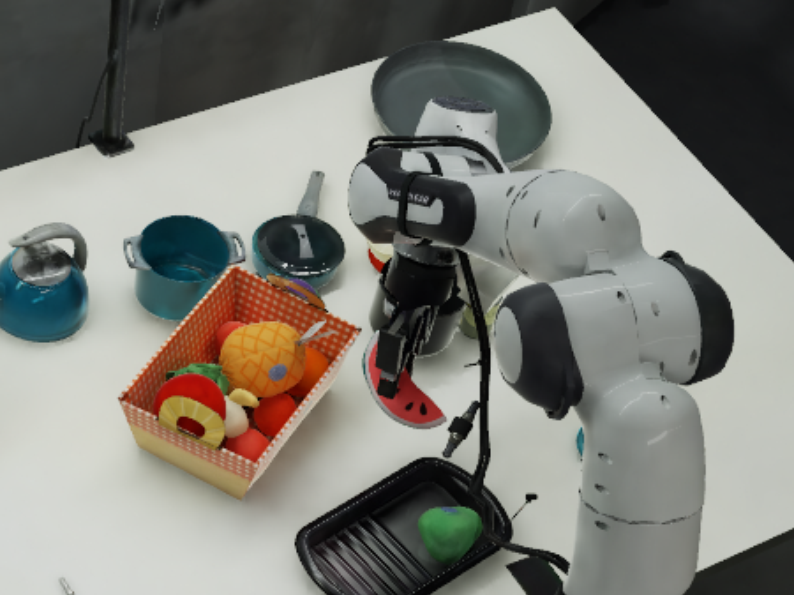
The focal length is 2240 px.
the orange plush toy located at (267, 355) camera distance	259 centimetres
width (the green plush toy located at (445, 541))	7 centimetres
